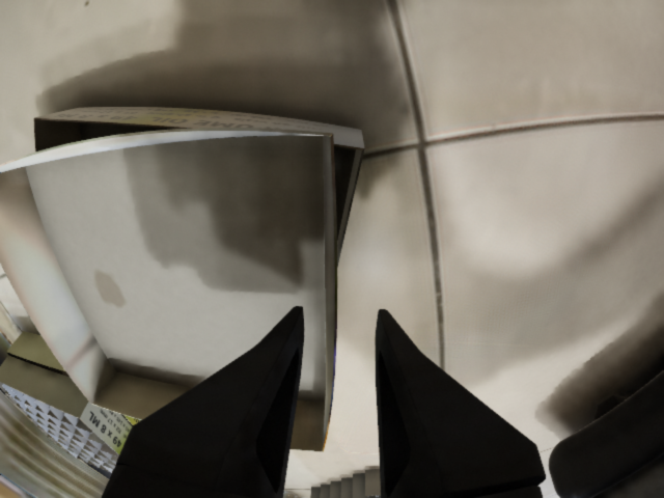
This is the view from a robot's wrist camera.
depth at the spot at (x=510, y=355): 20.0 centimetres
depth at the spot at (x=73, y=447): 22.4 centimetres
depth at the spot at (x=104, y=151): 10.1 centimetres
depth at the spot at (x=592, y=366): 21.2 centimetres
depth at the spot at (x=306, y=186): 10.7 centimetres
